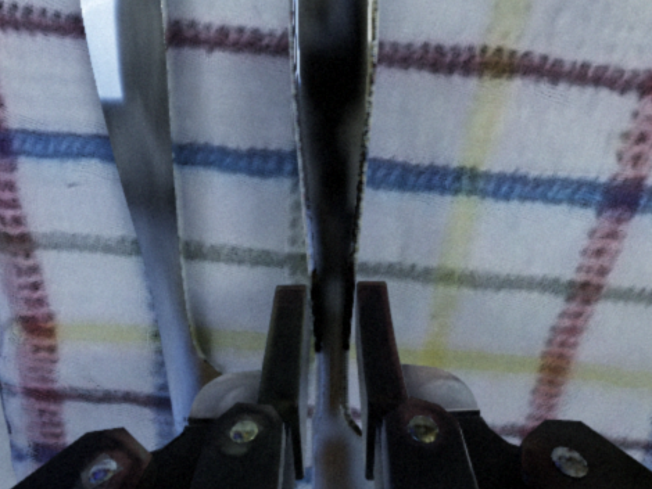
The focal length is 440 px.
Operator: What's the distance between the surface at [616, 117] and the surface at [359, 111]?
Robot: Somewhere around 2.9 inches.
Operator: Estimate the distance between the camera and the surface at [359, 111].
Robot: Looks like 3.5 inches.
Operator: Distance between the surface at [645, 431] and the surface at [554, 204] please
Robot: Straight line: 3.7 inches.
